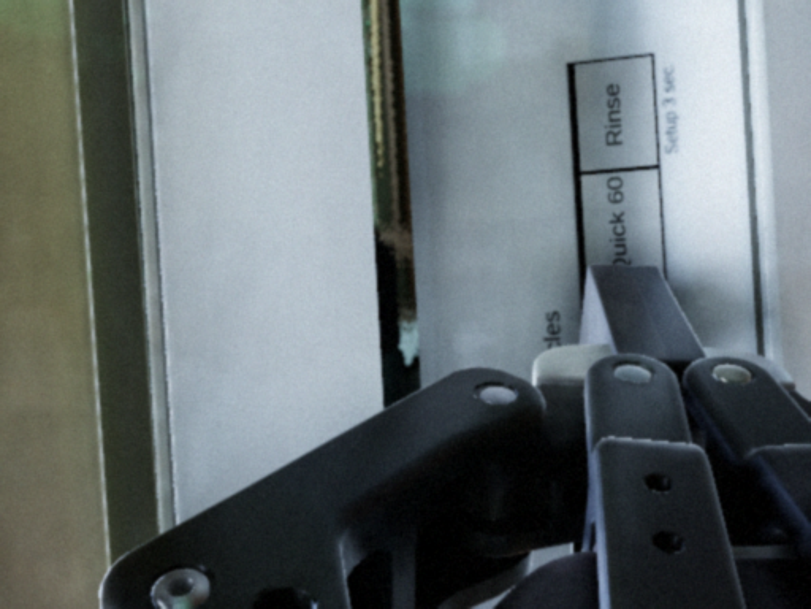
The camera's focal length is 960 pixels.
forward gap from the jaw tips along the gripper's pointing direction to the spot at pixel (797,8) (cm) ... 2.2
the spot at pixel (673,194) sideways distance from gripper (cm; positive means right) ... 1.0
range to the spot at pixel (772,95) from gripper tips (cm) ... 4.7
